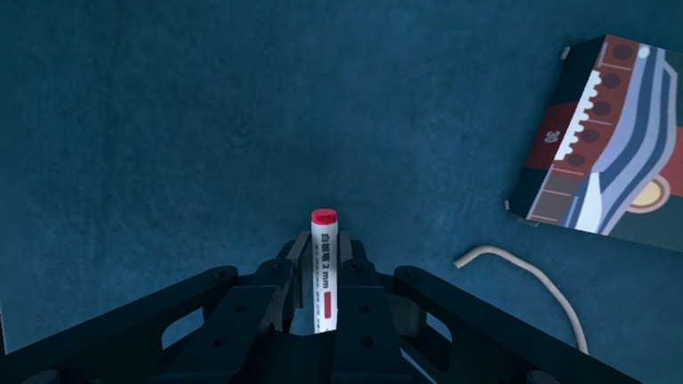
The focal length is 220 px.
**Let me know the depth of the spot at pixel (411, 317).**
0.071 meters.

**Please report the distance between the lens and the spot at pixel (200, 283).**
0.070 meters.

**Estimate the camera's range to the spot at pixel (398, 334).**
0.074 meters.

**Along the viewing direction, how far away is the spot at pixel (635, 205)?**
0.123 meters.

